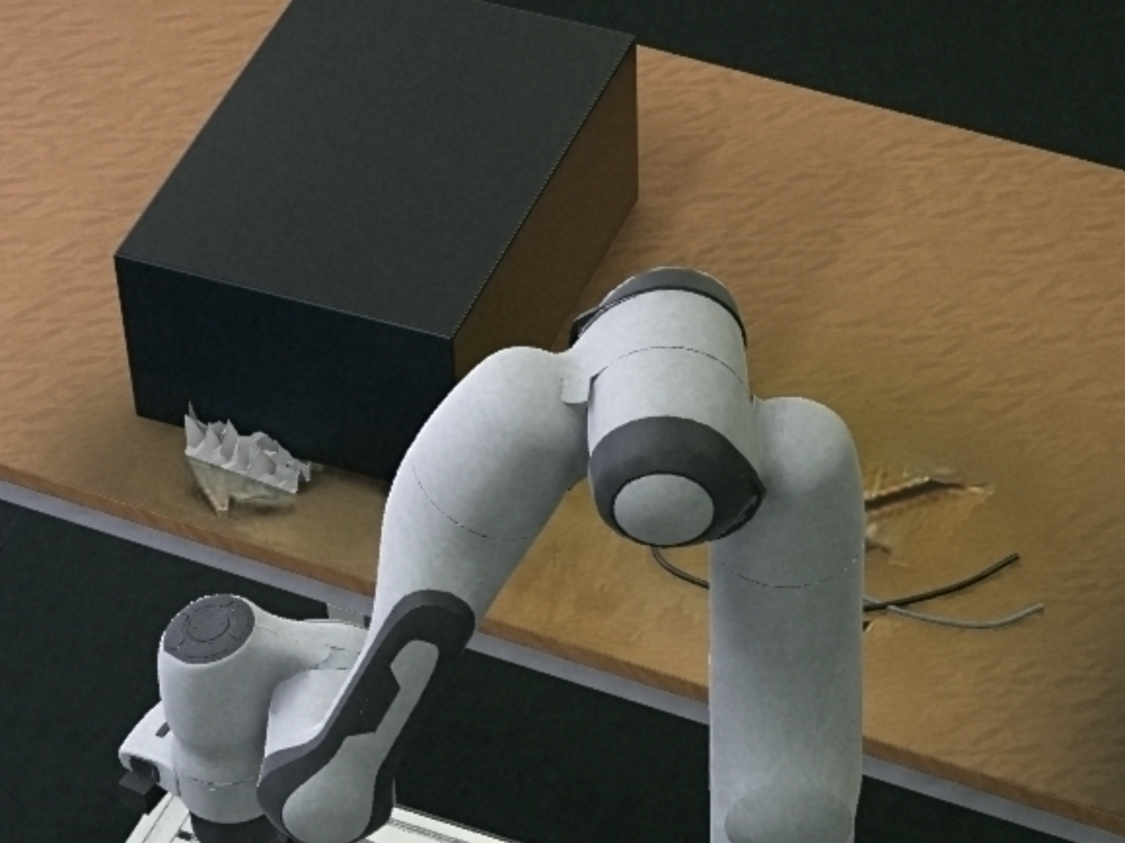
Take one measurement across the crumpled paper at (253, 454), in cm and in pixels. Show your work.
True size: about 12.7 cm
Opposite edges: (184, 427), (309, 477)
Apparent size = sqrt((309 - 184)^2 + (477 - 427)^2) = 135 px
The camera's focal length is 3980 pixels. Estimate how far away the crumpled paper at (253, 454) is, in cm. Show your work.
Distance from the camera = focal length * true size / apparent size = 3980 * 12.7 / 135 = 374.4 cm
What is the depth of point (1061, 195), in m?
3.825
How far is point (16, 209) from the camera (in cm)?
390.5
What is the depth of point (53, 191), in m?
3.919
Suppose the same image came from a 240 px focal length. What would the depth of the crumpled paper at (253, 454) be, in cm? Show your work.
Distance from the camera = focal length * true size / apparent size = 240 * 12.7 / 135 = 22.6 cm
